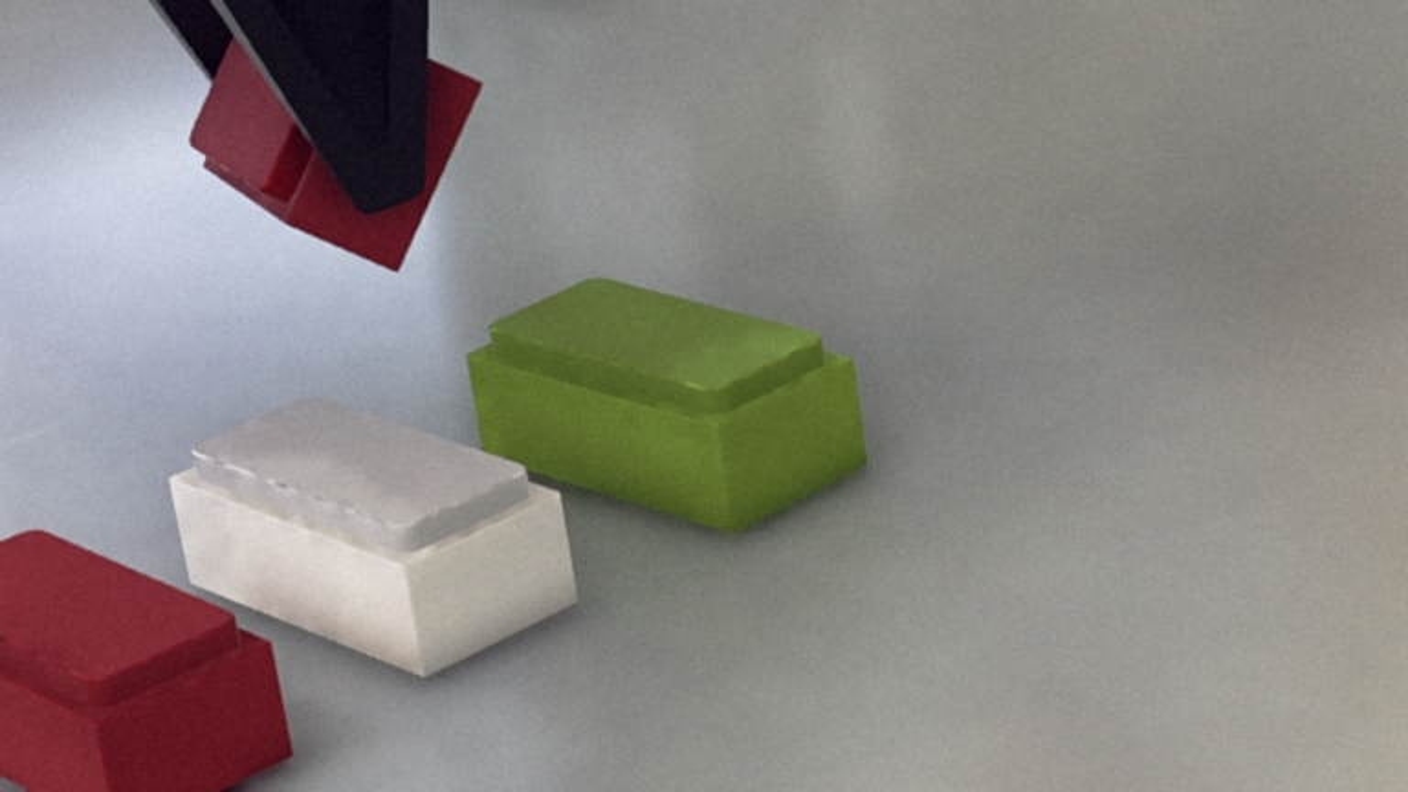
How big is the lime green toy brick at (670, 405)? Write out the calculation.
Real size ≈ 7.2 cm
Edges: (466, 353), (866, 456)
Size in pixels = √((866 − 466)² + (456 − 353)²) = 413 px
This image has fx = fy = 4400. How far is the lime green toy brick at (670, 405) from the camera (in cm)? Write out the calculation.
Depth = focal length × real size ÷ size in pixels = 4400 × 7.2 ÷ 413 = 76.7 cm
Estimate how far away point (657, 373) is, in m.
0.718
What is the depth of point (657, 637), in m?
0.683
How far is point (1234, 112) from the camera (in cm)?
87.0
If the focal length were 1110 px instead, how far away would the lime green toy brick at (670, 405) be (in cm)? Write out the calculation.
Depth = focal length × real size ÷ size in pixels = 1110 × 7.2 ÷ 413 = 19.4 cm
